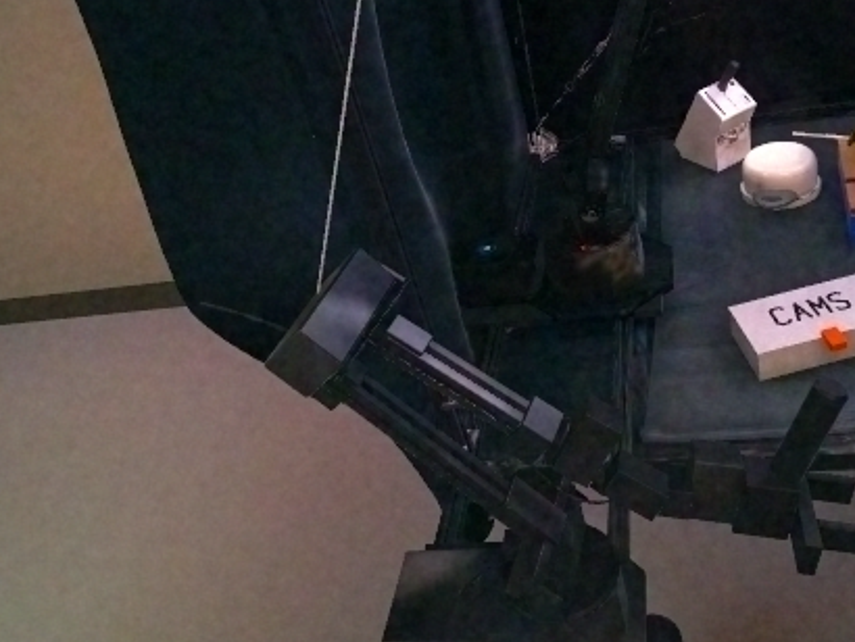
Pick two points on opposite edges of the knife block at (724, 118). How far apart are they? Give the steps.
Actual span ≈ 13.8 cm
Opposite edges: (703, 166), (739, 85)
Apparent span = √((739 − 703)² + (166 − 85)²) = 89 px
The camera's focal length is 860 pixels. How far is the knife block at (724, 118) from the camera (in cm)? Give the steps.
Depth = focal length × actual span ÷ apparent span = 860 × 13.8 ÷ 89 = 133.3 cm
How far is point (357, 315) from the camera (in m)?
0.598
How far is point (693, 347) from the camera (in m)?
1.045
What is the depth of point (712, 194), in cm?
133.0
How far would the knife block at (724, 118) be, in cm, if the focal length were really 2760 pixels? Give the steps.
Depth = focal length × actual span ÷ apparent span = 2760 × 13.8 ÷ 89 = 428.0 cm
